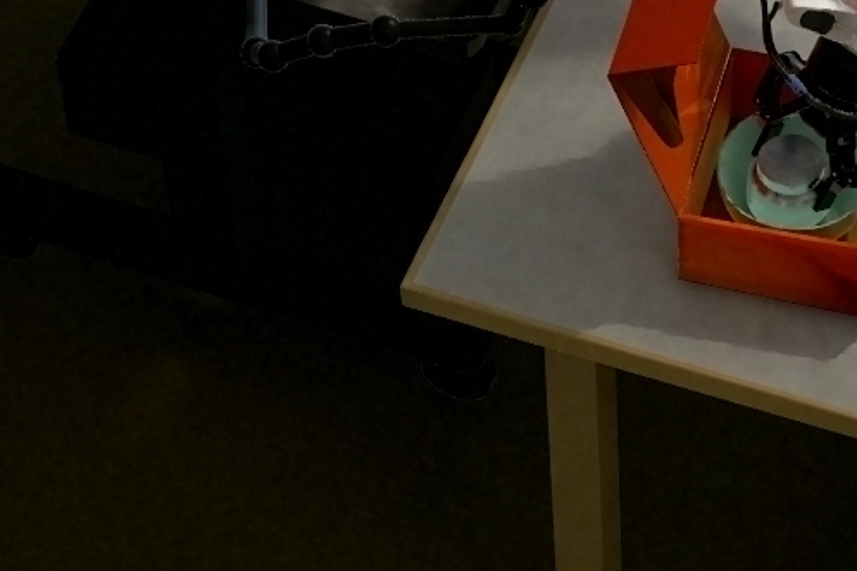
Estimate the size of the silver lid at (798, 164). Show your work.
Real size ≈ 6.3 cm
Opposite edges: (757, 164), (823, 164)
Size in pixels = 823 − 757 = 66 px
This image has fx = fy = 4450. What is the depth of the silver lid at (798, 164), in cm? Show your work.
Distance = focal length × real size / size in pixels = 4450 × 6.3 / 66 = 424.8 cm
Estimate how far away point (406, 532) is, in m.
4.962
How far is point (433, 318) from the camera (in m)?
4.997
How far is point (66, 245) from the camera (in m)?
5.098
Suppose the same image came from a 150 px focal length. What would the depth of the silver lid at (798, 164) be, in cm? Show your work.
Distance = focal length × real size / size in pixels = 150 × 6.3 / 66 = 14.3 cm
